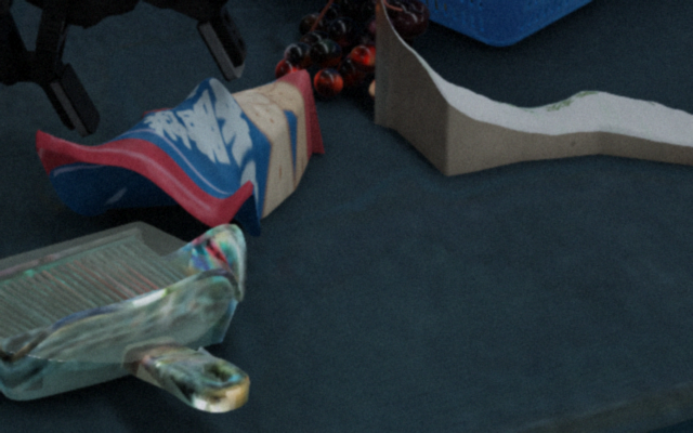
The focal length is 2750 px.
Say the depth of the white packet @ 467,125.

1.56 metres.

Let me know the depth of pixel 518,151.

1.58 metres.

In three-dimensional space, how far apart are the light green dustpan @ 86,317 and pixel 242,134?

0.20 metres.

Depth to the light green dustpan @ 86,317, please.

1.34 metres.

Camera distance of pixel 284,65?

1.64 metres.

